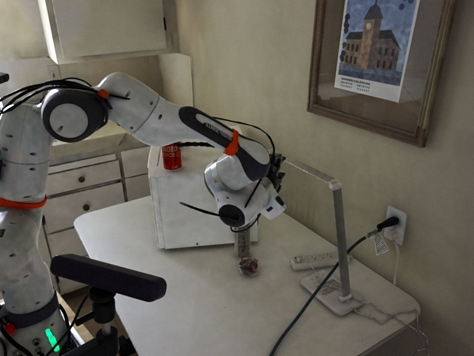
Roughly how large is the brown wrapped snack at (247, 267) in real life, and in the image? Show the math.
Real size ≈ 6.7 cm
Opposite edges: (239, 267), (259, 267)
Apparent size = 259 - 239 = 20 px
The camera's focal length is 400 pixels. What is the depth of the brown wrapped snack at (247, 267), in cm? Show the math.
Depth = focal length * real size / apparent size = 400 * 6.7 / 20 = 134.0 cm
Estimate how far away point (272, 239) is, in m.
1.569
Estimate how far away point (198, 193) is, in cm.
142.3
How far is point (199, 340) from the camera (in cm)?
112.0
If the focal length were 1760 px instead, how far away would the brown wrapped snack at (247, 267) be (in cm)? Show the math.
Depth = focal length * real size / apparent size = 1760 * 6.7 / 20 = 589.6 cm
